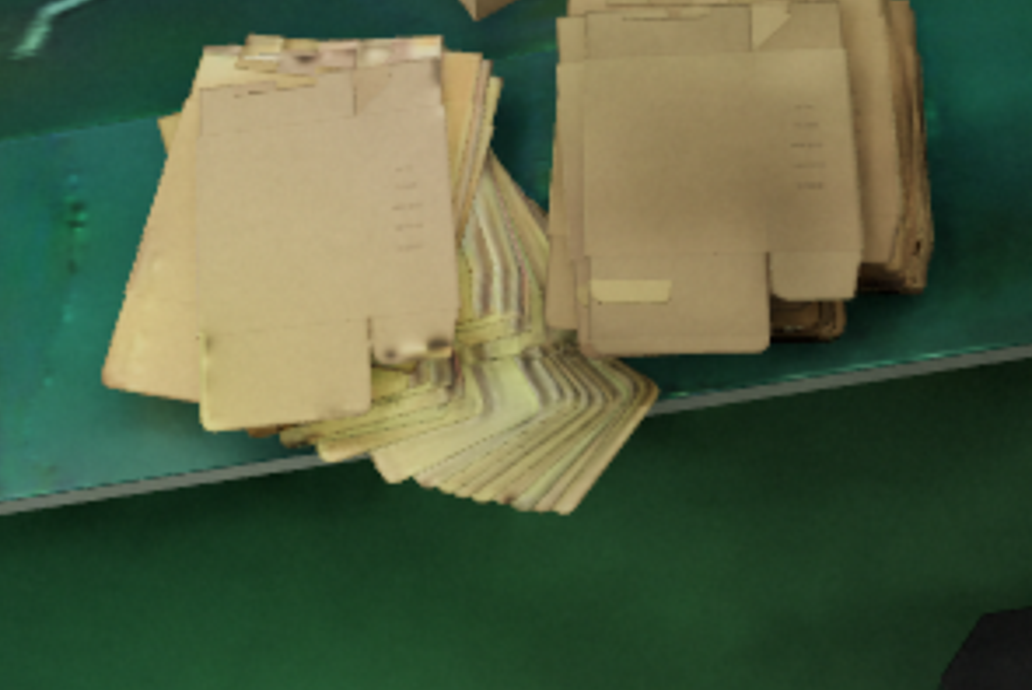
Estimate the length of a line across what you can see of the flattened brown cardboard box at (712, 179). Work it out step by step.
Physical size ≈ 24.8 cm
Opposite edges: (584, 185), (856, 173)
Size in pixels = sqrt((856 - 584)^2 + (185 - 173)^2) = 272 px
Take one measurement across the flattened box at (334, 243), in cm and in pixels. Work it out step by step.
Physical size ≈ 24.8 cm
Opposite edges: (196, 254), (453, 234)
Size in pixels = sqrt((453 - 196)^2 + (254 - 234)^2) = 258 px
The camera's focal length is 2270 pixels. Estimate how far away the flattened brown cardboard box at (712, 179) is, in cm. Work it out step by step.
Depth = focal length * physical size / size in pixels = 2270 * 24.8 / 272 = 207.0 cm
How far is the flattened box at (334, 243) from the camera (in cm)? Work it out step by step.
Depth = focal length * physical size / size in pixels = 2270 * 24.8 / 258 = 218.2 cm
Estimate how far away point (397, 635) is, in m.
2.78
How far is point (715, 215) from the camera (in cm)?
211.3
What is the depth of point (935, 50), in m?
2.27
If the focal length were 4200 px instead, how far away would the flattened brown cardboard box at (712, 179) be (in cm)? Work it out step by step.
Depth = focal length * physical size / size in pixels = 4200 * 24.8 / 272 = 382.9 cm
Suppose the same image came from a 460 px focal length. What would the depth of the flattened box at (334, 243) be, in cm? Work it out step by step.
Depth = focal length * physical size / size in pixels = 460 * 24.8 / 258 = 44.2 cm
